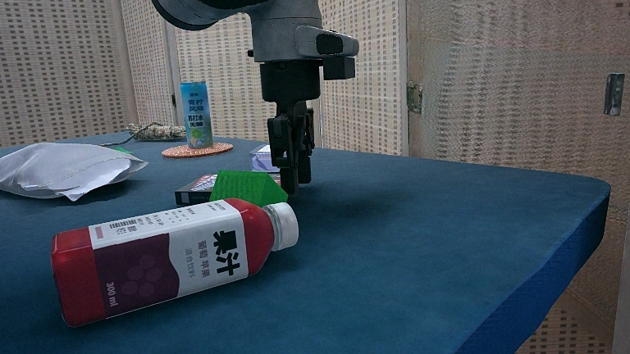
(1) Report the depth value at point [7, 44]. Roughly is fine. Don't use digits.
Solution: One hundred forty-nine centimetres.
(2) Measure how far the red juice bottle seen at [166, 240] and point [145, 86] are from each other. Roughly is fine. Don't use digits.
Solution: One hundred forty-three centimetres.
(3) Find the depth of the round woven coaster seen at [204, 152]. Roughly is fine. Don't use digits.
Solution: Ninety-two centimetres.
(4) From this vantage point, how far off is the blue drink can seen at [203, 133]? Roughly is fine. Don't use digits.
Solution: Ninety-six centimetres.
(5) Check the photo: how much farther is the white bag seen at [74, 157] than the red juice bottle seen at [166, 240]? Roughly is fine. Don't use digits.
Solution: Thirty-six centimetres.
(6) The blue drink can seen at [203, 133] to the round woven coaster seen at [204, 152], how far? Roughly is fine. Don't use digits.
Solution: Six centimetres.
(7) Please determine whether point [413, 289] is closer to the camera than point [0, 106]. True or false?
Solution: True.
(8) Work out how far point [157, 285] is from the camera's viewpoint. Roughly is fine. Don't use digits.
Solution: Thirty-one centimetres.
